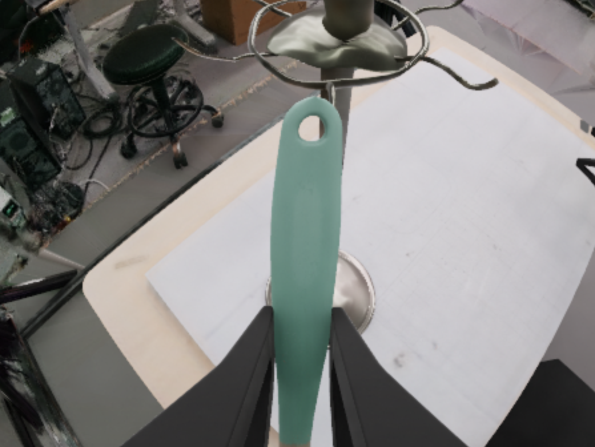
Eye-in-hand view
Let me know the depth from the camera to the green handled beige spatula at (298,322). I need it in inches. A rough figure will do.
4in
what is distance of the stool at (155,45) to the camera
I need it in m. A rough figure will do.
1.15m
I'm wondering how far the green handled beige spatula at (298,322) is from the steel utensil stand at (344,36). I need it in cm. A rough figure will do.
13cm
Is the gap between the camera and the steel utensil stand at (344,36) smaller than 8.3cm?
no
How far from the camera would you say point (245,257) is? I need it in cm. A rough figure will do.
56cm
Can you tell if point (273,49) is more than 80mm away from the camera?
yes
